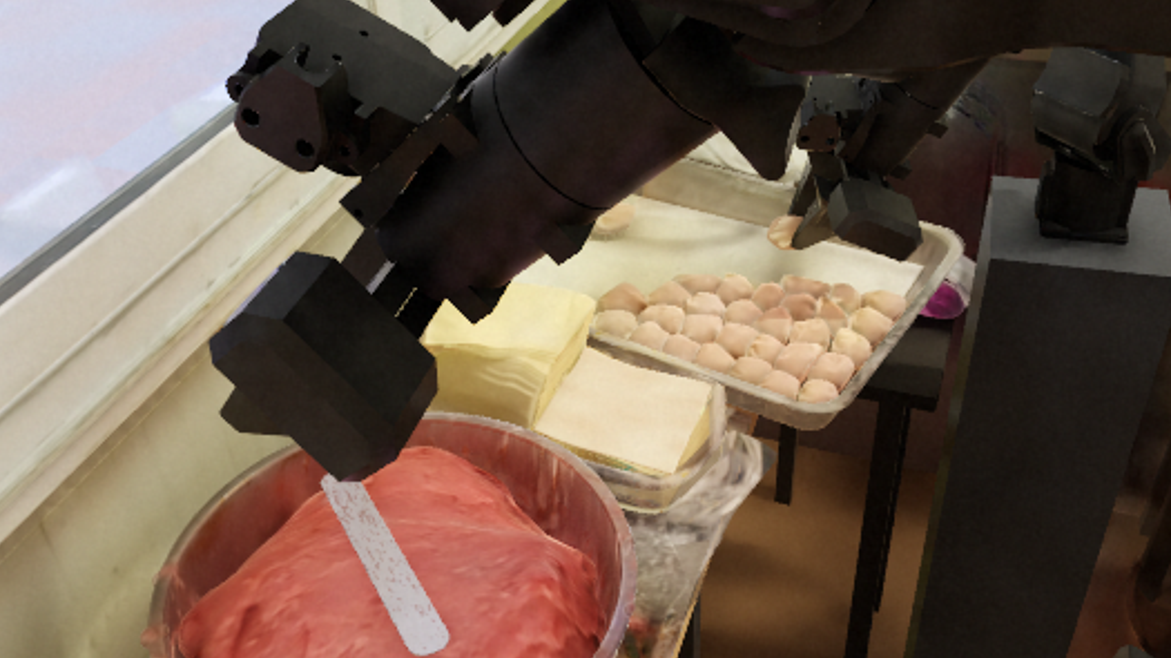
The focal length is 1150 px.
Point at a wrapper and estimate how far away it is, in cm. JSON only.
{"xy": [625, 409], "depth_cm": 74.8}
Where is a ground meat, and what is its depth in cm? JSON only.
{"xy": [273, 630], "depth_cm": 55.6}
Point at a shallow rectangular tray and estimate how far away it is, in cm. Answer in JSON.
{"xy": [940, 257], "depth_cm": 88.9}
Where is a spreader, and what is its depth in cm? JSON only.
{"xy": [398, 572], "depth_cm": 56.3}
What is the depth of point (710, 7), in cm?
27.9
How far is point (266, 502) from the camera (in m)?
0.675
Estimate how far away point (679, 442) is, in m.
0.721
